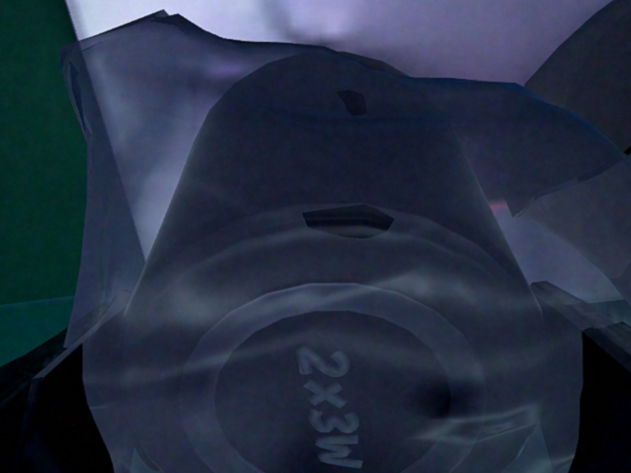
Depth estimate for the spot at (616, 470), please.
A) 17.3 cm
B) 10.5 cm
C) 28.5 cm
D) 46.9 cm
B

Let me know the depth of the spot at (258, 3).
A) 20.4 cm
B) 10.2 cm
A

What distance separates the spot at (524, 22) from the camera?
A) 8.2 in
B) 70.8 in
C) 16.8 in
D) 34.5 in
A

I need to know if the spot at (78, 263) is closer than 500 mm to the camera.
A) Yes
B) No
A

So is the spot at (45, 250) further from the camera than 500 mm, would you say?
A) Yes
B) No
B

